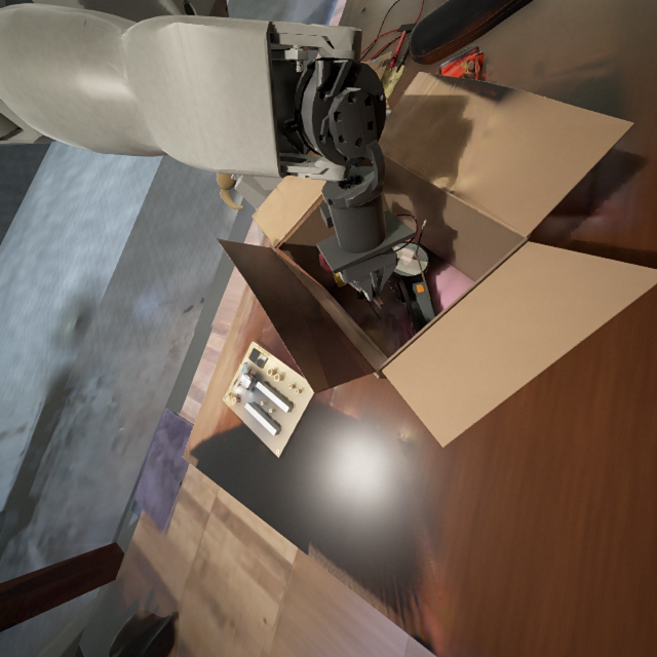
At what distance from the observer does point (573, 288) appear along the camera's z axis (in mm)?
197

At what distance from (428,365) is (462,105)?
0.314 m

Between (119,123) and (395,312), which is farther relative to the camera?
(395,312)

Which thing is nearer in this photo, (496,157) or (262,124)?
(262,124)

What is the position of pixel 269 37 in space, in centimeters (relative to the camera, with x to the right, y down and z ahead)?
(-4.0, -19.5, 16.4)

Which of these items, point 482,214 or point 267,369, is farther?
point 267,369

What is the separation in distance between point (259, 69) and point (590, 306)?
11.63 inches

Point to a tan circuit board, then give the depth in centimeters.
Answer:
[283,403], 52.3 centimeters

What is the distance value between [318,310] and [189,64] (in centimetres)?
23.8

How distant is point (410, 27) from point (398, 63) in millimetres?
125

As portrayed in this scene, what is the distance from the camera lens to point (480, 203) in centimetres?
27.5

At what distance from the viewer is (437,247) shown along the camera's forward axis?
44.5cm

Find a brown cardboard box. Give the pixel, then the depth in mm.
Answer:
(443, 129), 307 mm

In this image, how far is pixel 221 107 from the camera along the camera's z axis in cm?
18.9

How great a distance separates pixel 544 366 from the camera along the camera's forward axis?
0.181 m

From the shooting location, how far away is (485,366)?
8.23 inches

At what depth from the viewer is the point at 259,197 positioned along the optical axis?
121.3 cm

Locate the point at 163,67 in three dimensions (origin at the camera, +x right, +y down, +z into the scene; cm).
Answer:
(-12.1, -19.1, 18.0)

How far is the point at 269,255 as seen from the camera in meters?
0.380
